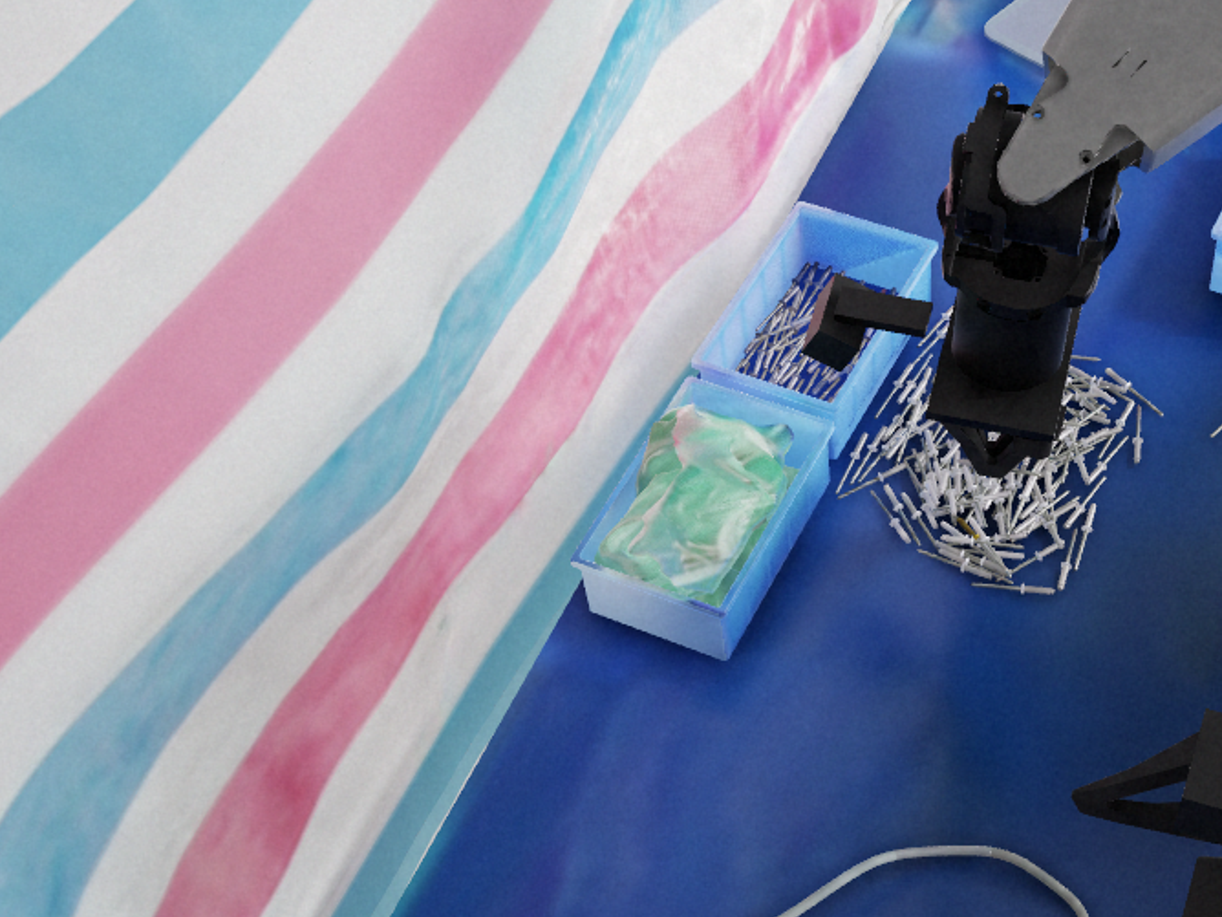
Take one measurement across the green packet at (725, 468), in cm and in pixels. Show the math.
Physical size ≈ 8.2 cm
Edge pixels: (644, 453), (788, 481)
Size in the image = √((788 - 644)² + (481 - 453)²) = 147 px
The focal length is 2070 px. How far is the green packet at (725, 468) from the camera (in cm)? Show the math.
Depth = focal length · physical size / size in the image = 2070 · 8.2 / 147 = 115.5 cm
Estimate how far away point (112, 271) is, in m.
0.804
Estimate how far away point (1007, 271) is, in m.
1.065
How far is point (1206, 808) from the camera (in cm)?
77.3
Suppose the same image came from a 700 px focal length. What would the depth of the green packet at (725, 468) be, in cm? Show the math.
Depth = focal length · physical size / size in the image = 700 · 8.2 / 147 = 39.0 cm
